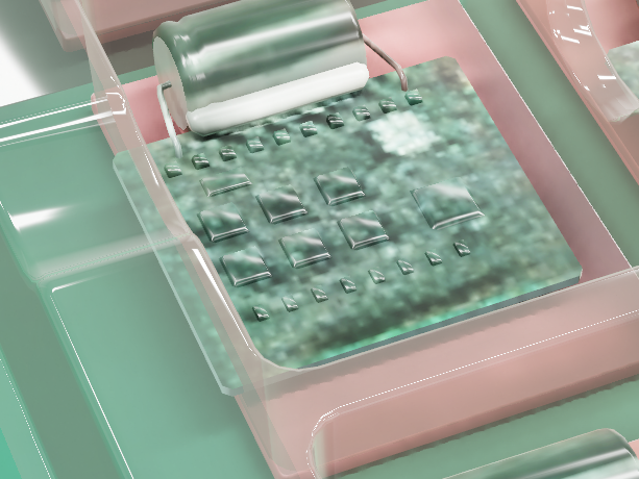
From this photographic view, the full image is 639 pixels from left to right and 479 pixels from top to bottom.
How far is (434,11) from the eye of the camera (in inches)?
15.65

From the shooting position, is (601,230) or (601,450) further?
(601,230)

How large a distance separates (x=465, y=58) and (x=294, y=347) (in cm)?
6.4

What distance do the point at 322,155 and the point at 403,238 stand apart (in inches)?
0.71

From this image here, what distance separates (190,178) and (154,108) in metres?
0.022

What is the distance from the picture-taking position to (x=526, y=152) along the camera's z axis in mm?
379

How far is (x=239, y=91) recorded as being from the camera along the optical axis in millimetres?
369

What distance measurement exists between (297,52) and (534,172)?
38mm

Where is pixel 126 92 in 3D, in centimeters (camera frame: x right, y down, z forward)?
(-2.8, -2.1, 38.6)

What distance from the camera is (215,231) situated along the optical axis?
0.358 metres

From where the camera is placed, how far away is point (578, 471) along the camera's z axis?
319 mm

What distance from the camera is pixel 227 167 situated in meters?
0.366

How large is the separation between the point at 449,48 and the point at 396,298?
0.178 feet

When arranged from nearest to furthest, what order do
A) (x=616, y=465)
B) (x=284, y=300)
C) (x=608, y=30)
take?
(x=616, y=465)
(x=284, y=300)
(x=608, y=30)

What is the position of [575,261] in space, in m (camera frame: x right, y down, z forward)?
(0.034, 0.003, 0.357)

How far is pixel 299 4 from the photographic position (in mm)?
372

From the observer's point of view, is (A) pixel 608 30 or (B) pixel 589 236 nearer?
(B) pixel 589 236

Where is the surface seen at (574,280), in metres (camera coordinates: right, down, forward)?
(0.034, 0.006, 0.356)

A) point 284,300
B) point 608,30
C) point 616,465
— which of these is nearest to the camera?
point 616,465

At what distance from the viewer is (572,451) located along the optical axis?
1.056ft

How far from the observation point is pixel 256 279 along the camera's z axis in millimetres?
354
